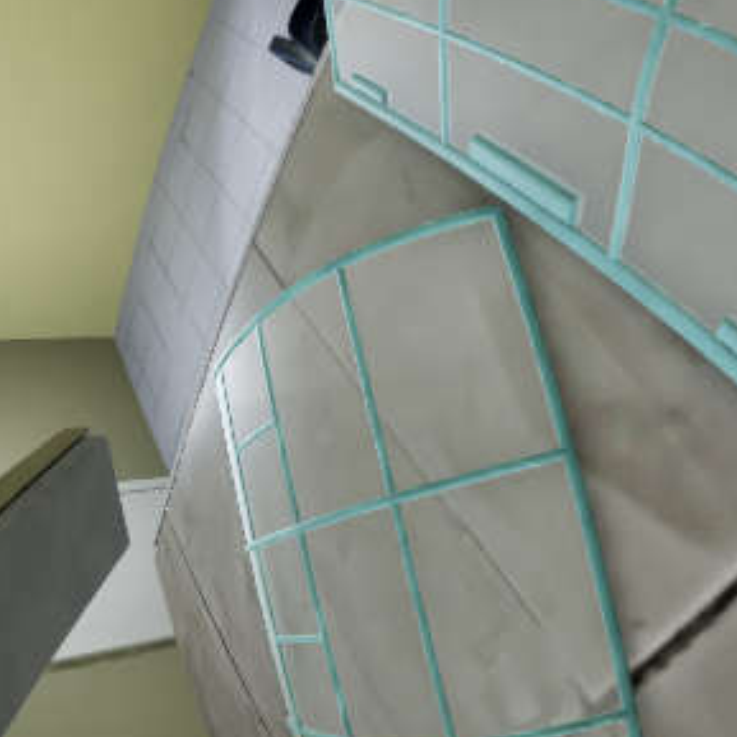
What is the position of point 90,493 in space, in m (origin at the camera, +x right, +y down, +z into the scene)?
(-0.036, 0.015, 0.081)

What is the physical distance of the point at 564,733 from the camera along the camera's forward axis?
209 millimetres

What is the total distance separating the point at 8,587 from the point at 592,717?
0.215 metres

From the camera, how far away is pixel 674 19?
0.154 meters

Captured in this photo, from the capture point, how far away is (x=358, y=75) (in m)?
0.318

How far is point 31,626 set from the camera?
6.3 cm

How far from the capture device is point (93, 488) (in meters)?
0.081

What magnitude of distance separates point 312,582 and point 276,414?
0.076 meters

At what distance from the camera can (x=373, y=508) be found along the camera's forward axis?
0.255 meters

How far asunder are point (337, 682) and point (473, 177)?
0.722ft

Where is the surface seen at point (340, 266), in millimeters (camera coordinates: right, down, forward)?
(-12, -42, 277)

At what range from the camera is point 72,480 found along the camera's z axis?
76mm

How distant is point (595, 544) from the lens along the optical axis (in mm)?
223

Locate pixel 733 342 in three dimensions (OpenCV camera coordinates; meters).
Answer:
(0.106, -0.010, 0.177)

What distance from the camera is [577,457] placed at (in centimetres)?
23.2

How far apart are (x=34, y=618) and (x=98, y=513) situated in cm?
2.0

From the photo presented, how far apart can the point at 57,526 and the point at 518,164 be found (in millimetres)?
211
